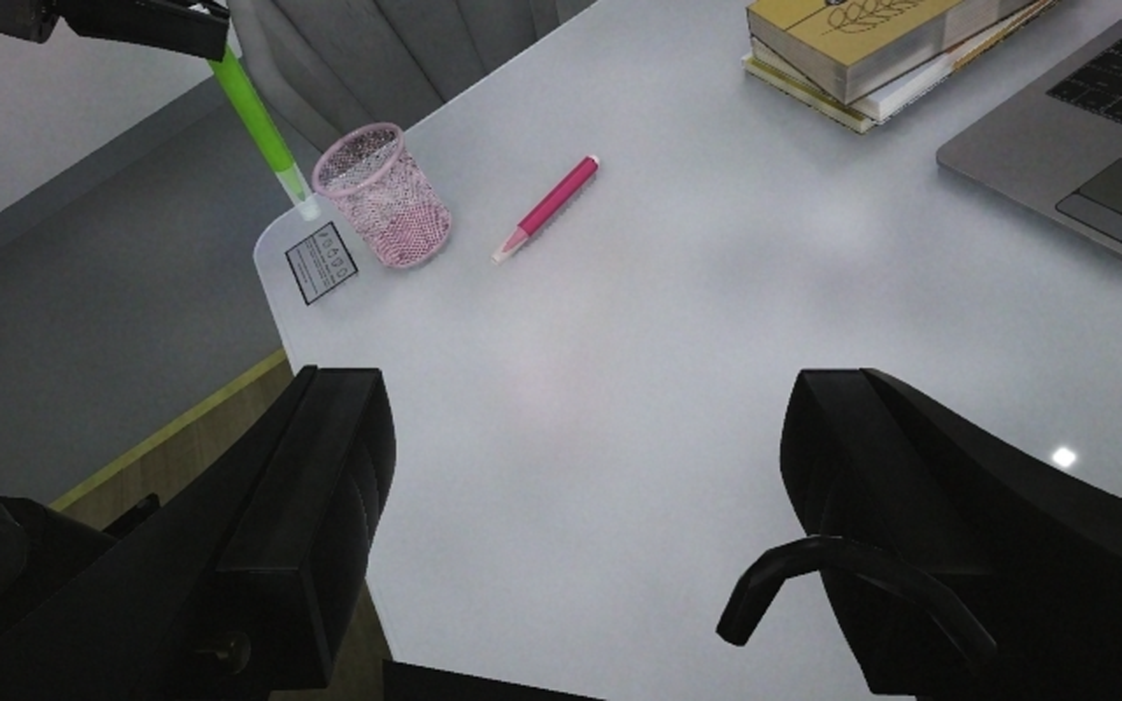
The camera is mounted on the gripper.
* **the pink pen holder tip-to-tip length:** 0.124 meters
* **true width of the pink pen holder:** 0.076 meters
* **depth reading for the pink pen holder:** 0.654 meters
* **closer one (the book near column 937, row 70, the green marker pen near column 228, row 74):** The green marker pen
